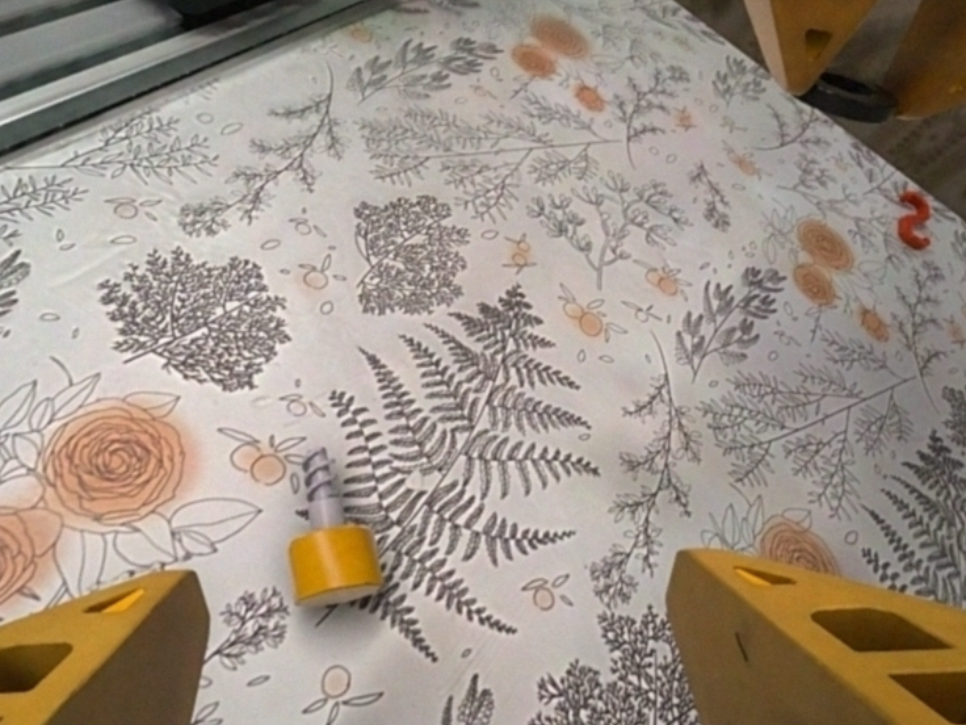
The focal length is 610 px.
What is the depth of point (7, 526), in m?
0.17
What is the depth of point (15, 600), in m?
0.16
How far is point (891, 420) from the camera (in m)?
0.30
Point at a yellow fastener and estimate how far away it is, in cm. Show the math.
Pixel: (318, 569)
Endpoints: (314, 448), (340, 602)
Span in pixels = √((340 - 314)² + (602 - 448)²) = 156 px
Actual span ≈ 4.6 cm
Distance = focal length × actual span / span in pixels = 610 × 4.6 / 156 = 18.0 cm
